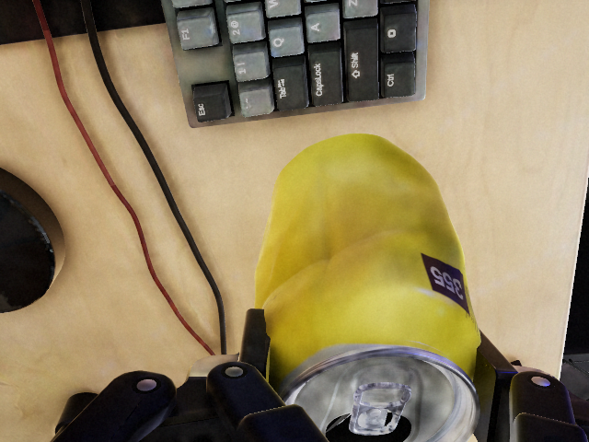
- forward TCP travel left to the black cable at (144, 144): 16.8 cm
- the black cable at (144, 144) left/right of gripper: left
